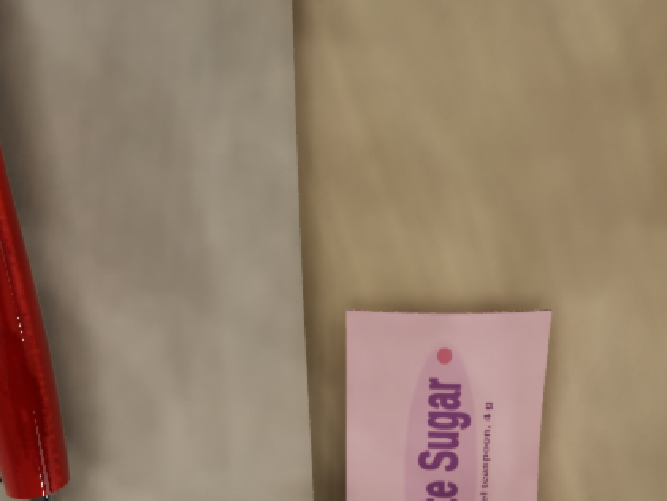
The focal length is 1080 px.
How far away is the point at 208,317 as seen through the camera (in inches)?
7.15

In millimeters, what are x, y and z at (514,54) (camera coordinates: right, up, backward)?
(29, 31, -173)

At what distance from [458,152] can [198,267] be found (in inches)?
1.85

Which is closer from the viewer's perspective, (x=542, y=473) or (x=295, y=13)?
(x=295, y=13)

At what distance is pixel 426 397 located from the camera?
0.609 feet

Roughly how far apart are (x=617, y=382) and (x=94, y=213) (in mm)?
94

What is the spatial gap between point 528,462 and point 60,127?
9.8cm

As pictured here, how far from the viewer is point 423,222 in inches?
7.14

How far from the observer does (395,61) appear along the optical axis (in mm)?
174

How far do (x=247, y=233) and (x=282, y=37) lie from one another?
3.2 cm

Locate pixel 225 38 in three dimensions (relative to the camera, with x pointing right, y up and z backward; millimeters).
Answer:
(-17, 33, -170)

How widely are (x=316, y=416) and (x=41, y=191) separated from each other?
0.200 ft

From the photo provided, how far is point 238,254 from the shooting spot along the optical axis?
7.03 inches

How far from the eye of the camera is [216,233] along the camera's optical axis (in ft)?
0.58

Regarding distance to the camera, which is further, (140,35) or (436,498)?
(436,498)

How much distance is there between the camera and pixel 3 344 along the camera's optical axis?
17.2cm

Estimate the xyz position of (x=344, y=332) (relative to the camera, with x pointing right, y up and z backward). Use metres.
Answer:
(0.002, -0.014, -0.187)

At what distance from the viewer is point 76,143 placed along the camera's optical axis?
0.18 metres

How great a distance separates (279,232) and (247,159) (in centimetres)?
1.3

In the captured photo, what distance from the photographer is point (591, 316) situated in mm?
185
